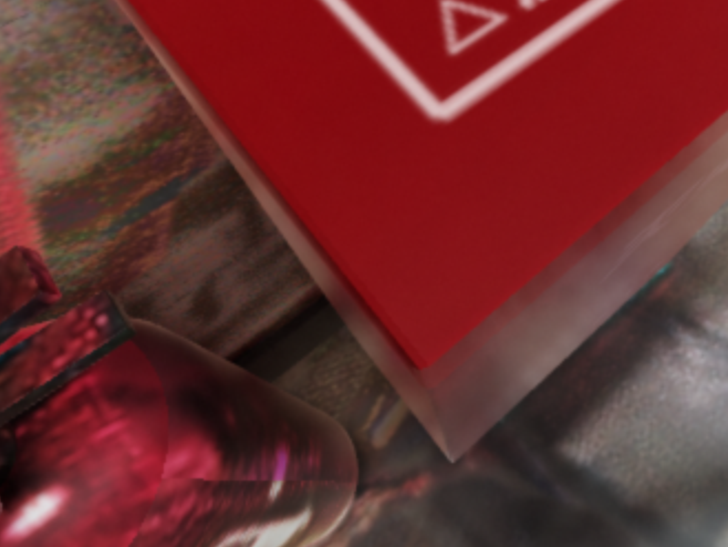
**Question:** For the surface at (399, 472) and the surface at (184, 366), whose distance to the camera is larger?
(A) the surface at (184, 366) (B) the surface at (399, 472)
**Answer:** B

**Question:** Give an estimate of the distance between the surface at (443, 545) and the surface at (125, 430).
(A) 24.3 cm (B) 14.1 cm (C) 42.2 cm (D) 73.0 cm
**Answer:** C

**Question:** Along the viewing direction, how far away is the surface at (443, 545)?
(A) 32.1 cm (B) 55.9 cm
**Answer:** B

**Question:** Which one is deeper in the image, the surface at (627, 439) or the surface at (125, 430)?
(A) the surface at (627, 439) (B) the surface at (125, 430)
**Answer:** A

